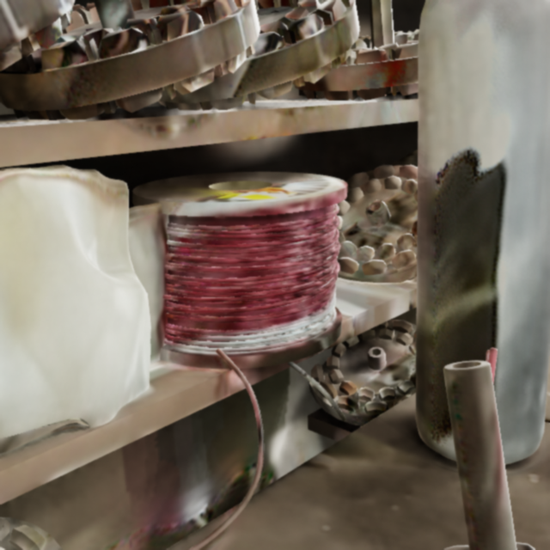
Give me the range from the camera to the red wire spool @ (266, 301). [millimetres] 386
The surface at (325, 511) or the surface at (161, 449), which one's closer? surface at (325, 511)
Where along the depth axis is the surface at (388, 283), counting from the camera in millimetres? 540
Which sits closer to the camera, the surface at (10, 257) or the stator @ (476, 474), in this frame? stator @ (476, 474)
Distance of the surface at (130, 51) from the lens in millimetres? 287
